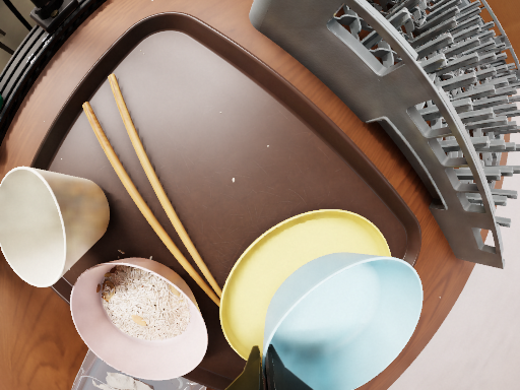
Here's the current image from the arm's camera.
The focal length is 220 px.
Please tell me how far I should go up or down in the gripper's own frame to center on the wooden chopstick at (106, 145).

up by 13.0 centimetres

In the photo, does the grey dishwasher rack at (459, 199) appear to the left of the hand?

no

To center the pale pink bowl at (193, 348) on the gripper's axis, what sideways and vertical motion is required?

left by 6.1 centimetres; down by 4.8 centimetres

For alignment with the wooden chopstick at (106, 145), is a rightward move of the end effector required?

no

